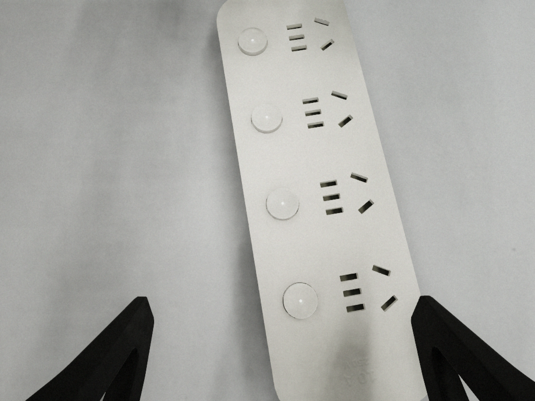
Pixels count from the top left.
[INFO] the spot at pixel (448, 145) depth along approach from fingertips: 10.1 cm
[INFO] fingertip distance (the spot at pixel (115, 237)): 10.9 cm
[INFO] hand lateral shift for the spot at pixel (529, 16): right: 15.6 cm
